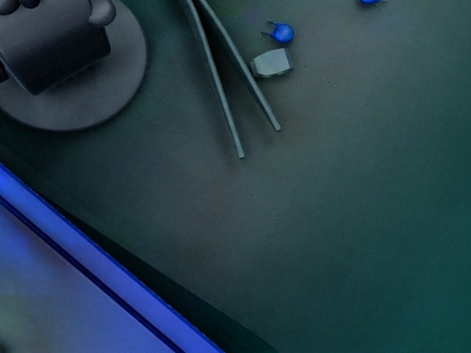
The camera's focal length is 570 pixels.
1. The light grey faceted block at [276, 64] length? Give it in centimeters. Digits only.
1.4
2. Range to the light grey faceted block at [276, 64]? Give it in centimeters. Digits only.
19.8
